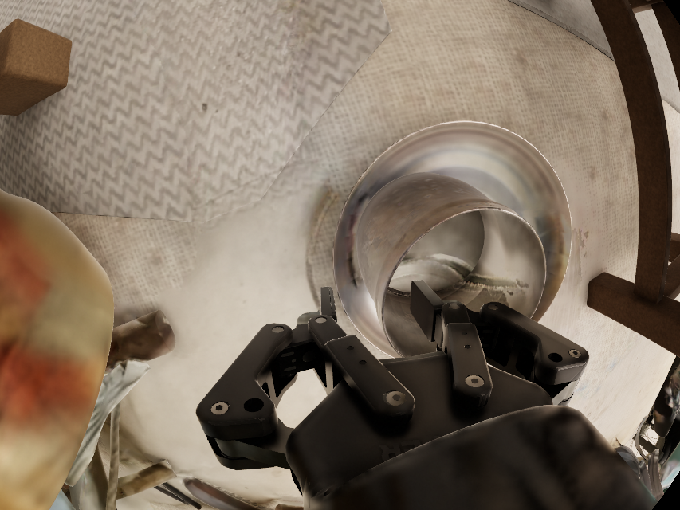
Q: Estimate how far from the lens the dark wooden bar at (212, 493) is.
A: Its depth is about 369 millimeters.
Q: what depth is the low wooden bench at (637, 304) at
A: The depth is 225 millimeters.
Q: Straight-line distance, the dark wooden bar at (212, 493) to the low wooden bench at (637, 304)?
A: 725 millimeters or so.
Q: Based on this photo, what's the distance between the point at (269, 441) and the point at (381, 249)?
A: Estimated: 134 millimeters.
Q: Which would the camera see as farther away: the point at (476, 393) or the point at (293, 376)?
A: It's the point at (293, 376).
